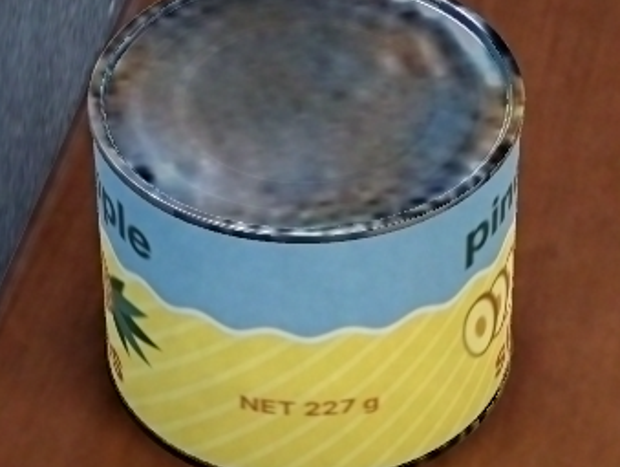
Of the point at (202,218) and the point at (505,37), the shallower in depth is the point at (202,218).
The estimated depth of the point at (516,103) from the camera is 0.457m.
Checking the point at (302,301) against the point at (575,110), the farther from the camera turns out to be the point at (575,110).
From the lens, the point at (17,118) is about 0.514m away.
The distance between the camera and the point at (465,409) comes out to 0.474m.
